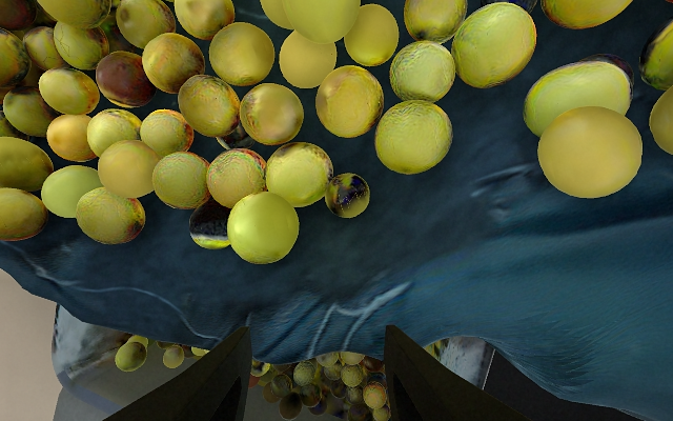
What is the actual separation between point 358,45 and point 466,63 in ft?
0.166

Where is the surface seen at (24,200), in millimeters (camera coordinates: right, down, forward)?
(-184, -6, 199)

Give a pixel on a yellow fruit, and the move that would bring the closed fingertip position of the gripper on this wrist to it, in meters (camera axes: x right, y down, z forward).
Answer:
(117, 176), offset (-0.113, -0.061, 0.072)

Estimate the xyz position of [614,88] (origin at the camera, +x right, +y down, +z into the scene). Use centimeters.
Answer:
(10.4, -4.5, 12.6)

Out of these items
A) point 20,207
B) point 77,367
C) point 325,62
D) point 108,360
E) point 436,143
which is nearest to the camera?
point 436,143

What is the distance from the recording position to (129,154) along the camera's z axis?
0.185 m

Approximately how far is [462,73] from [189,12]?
144 mm

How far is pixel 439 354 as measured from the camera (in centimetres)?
33.2

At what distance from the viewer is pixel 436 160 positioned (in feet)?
0.508

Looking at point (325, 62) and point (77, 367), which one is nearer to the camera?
point (325, 62)

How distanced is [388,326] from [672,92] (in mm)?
124

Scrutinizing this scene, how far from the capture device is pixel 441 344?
13.14 inches

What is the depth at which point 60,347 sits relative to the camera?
1.237 ft

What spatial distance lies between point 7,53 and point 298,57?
0.564 feet

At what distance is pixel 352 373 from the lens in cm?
36.4

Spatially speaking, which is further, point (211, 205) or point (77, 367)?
point (77, 367)

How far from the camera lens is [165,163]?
182 millimetres

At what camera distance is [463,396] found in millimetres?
64
